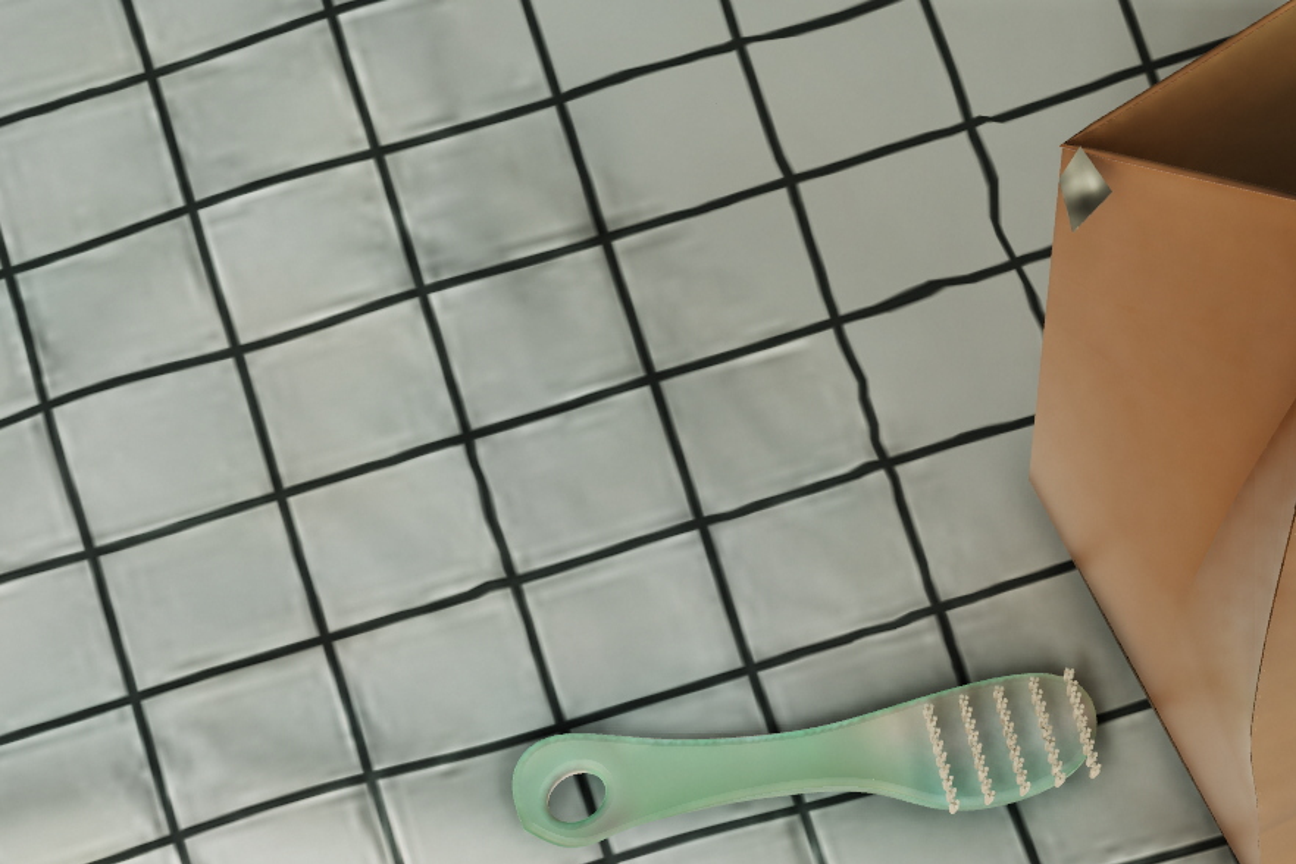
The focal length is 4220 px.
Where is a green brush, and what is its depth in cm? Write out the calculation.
Position in the image: (948, 767)
Edge pixels: (515, 805), (1095, 729)
Apparent size = sqrt((1095 - 515)^2 + (805 - 729)^2) = 585 px
True size ≈ 14.2 cm
Depth = focal length * true size / apparent size = 4220 * 14.2 / 585 = 102.4 cm
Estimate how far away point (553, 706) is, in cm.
103.8
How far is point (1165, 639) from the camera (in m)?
1.001
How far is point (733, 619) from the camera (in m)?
1.042
